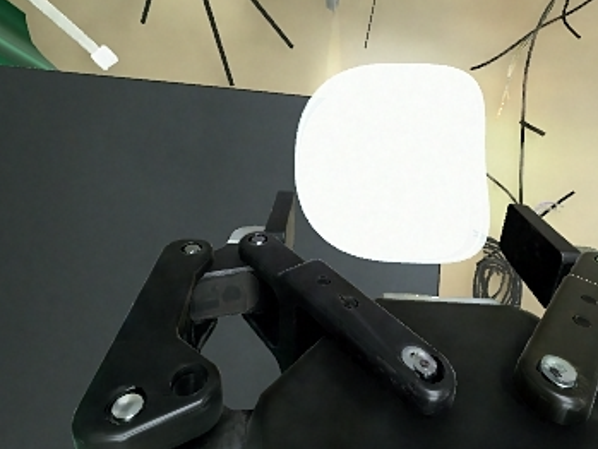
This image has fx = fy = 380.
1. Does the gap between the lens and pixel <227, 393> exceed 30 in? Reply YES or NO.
NO.
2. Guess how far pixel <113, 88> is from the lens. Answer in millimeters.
Roughly 378 mm.
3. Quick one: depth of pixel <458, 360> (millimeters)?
Roughly 80 mm.
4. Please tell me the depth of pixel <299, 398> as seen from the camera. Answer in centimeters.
Roughly 7.3 cm.
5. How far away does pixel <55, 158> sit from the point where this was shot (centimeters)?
Roughly 38.1 cm.
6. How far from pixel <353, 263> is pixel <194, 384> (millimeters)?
Roughly 291 mm.
